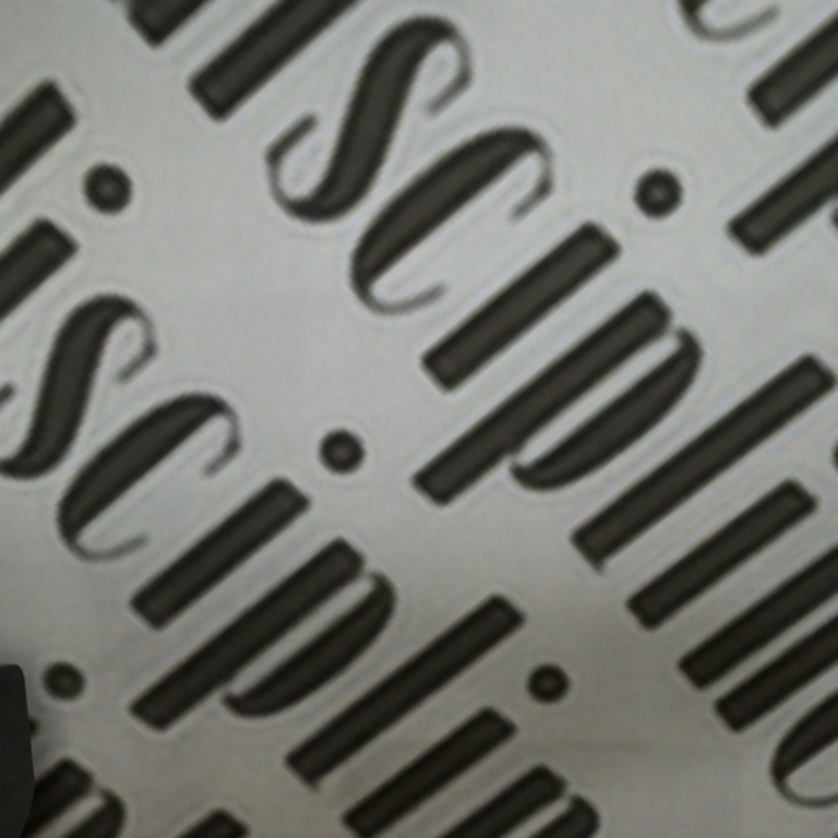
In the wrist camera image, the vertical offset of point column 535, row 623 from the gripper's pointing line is 6 mm up.
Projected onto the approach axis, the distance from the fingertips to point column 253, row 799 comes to 7 mm.
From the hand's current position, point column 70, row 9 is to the left.
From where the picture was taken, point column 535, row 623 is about 101 mm away.
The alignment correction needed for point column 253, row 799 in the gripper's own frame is 25 mm left and 14 mm down.
